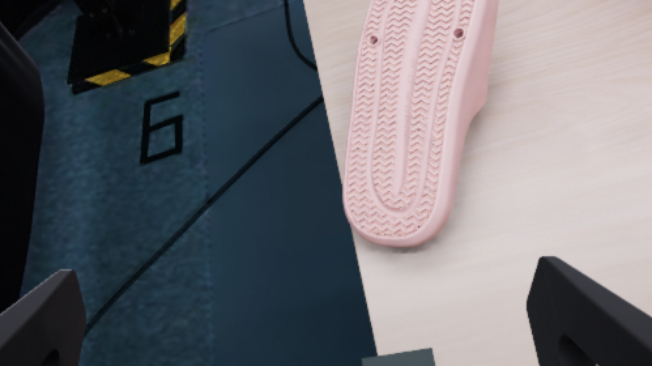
For the fingertips to be even with the surface at (650, 161), the arm must advance 30 cm.
From the hand's current position, the surface at (358, 132) is to the right.
Seen from the camera, the surface at (358, 132) lies at a depth of 50 cm.
